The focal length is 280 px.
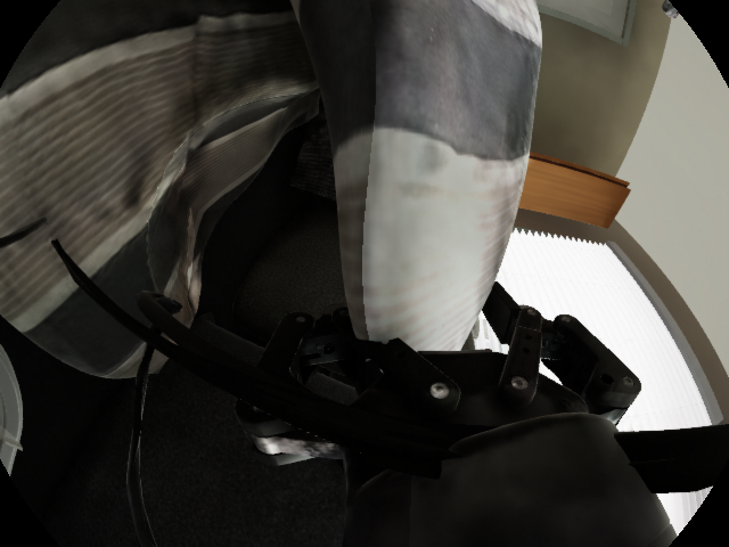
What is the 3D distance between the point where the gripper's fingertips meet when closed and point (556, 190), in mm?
1490

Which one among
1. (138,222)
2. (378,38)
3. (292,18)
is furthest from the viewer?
(292,18)

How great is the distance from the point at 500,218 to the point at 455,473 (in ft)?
0.363

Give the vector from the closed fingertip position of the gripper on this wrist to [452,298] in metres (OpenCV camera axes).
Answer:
(-0.002, 0.001, -0.062)

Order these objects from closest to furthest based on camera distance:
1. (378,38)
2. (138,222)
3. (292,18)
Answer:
(378,38), (138,222), (292,18)

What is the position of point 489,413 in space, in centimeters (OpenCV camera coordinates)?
(3.6, 4.0, 6.9)

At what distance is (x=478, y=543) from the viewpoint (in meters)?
0.022

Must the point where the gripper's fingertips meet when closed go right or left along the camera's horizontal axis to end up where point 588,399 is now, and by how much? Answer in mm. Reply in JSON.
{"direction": "right", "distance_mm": 43}

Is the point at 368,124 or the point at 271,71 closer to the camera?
the point at 368,124

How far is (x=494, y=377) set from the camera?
0.270 feet

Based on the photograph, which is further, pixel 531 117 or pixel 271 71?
pixel 271 71

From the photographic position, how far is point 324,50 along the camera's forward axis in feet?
0.260

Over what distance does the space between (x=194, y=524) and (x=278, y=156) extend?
1.813ft

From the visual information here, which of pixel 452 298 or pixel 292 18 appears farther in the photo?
pixel 292 18

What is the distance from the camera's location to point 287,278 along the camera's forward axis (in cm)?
45.3

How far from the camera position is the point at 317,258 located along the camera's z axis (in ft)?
1.592

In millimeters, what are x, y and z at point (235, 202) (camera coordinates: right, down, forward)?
(-197, -109, 390)

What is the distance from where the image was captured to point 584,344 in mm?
91

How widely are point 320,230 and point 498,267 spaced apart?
0.446 meters

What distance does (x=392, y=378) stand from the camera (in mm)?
81

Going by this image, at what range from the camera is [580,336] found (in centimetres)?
9.6

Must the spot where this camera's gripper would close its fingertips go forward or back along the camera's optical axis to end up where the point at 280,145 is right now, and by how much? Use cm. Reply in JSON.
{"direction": "forward", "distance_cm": 31.6}

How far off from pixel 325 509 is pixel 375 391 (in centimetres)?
19.4

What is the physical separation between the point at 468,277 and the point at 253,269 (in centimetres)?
42.5

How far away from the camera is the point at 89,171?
0.248 feet

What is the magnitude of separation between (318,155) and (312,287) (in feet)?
0.779

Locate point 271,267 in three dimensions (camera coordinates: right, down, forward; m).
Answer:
(-0.160, -0.011, 0.468)
